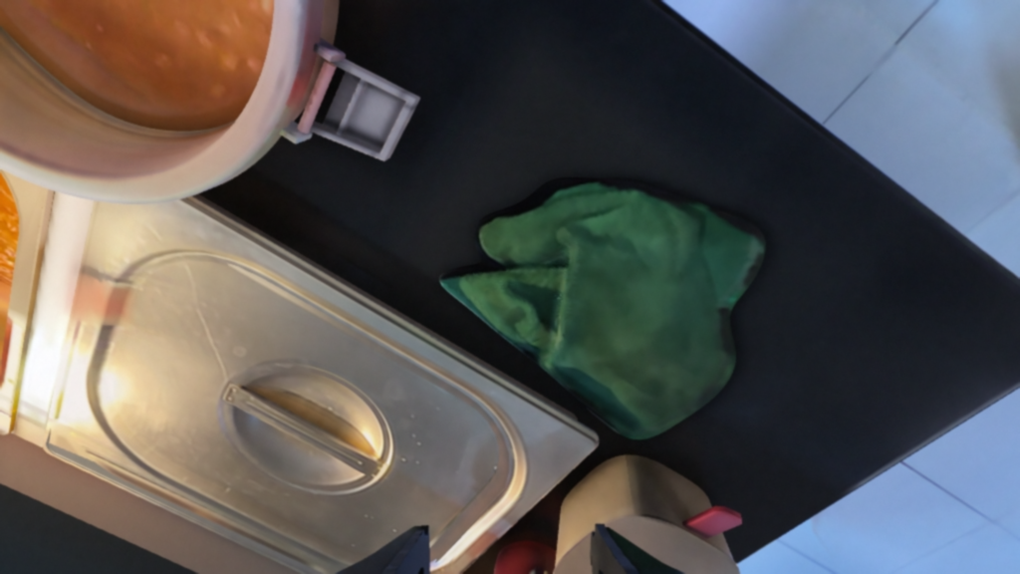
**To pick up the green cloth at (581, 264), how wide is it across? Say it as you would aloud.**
Seventeen centimetres

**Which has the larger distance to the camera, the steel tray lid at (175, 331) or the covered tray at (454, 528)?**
The covered tray

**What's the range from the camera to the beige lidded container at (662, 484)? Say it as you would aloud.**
Thirty-four centimetres

